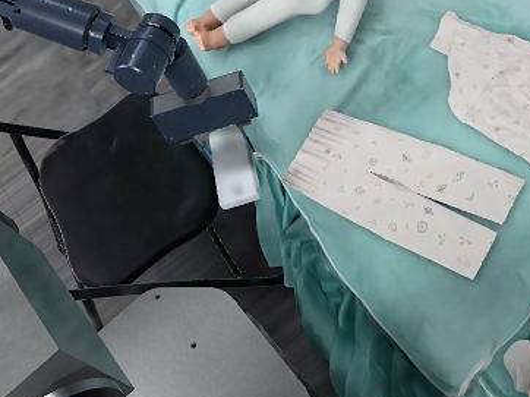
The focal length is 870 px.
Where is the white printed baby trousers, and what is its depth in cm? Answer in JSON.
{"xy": [384, 195], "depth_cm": 147.8}
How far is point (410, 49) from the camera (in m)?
1.620
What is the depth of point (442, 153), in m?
1.488
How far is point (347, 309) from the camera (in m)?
1.545
